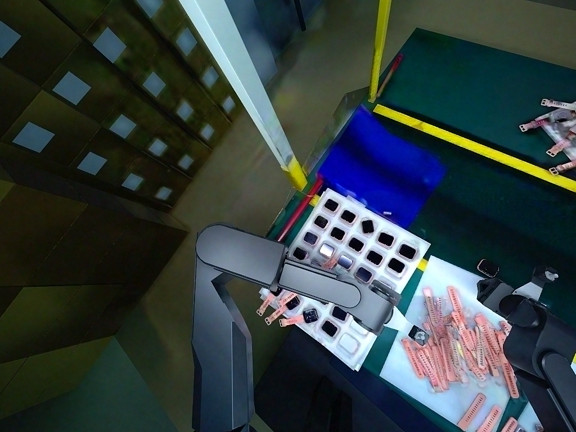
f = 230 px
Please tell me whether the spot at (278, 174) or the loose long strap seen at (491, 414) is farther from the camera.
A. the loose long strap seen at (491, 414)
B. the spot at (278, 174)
B

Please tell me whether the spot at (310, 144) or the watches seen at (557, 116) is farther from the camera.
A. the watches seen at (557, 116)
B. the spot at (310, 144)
B

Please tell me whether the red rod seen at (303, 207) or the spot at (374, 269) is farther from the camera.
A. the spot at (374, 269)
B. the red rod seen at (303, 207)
B

